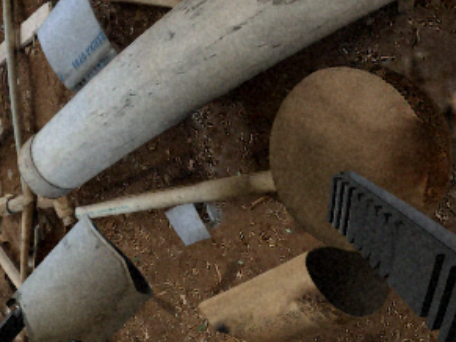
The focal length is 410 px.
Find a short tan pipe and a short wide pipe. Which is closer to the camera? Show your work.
Short tan pipe: pixel (300, 298), depth ≈ 40.4 cm
Short wide pipe: pixel (55, 312), depth ≈ 28.2 cm
Compare the depths: 28.2 < 40.4
Closer: short wide pipe
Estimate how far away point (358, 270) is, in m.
0.43
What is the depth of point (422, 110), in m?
0.30
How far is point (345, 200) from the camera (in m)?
0.09
